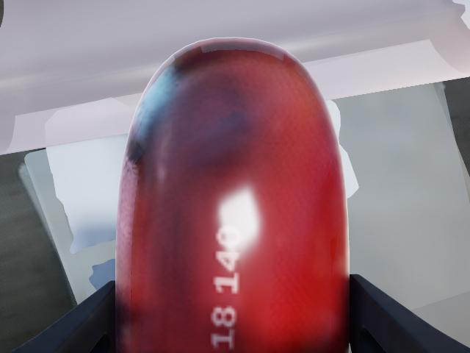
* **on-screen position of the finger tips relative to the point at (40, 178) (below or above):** below
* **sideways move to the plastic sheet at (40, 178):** 3.9 inches to the left
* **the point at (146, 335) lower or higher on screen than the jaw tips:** lower
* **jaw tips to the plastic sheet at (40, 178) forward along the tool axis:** 3.1 inches
